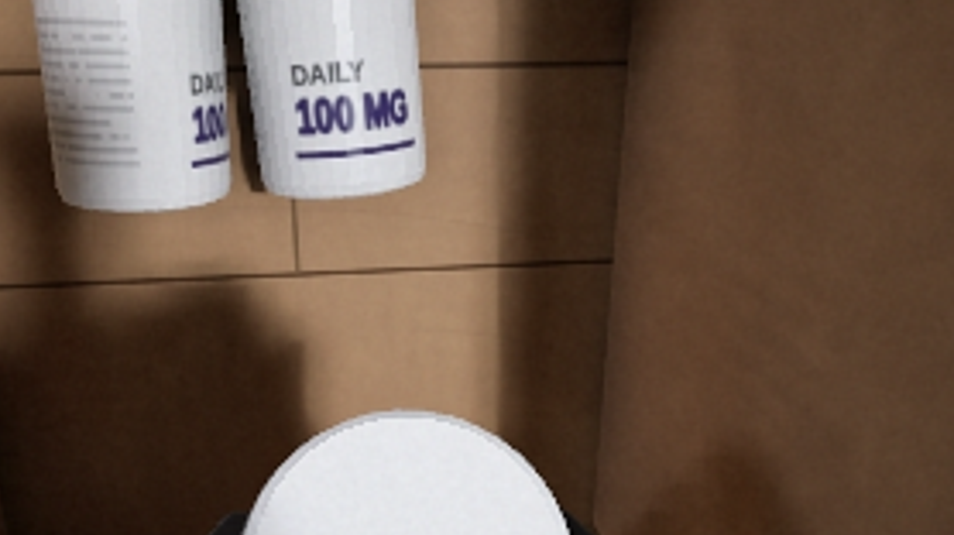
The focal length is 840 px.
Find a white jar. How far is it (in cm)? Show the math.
Location: (327, 1)
Endpoints: (245, 54), (418, 39)
Span in the image = √((418 - 245)² + (54 - 39)²) = 174 px
Real span ≈ 3.8 cm
Distance = focal length · real span / span in the image = 840 · 3.8 / 174 = 18.3 cm
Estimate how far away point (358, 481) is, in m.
0.088
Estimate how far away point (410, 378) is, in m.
0.245
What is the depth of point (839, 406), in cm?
13.6
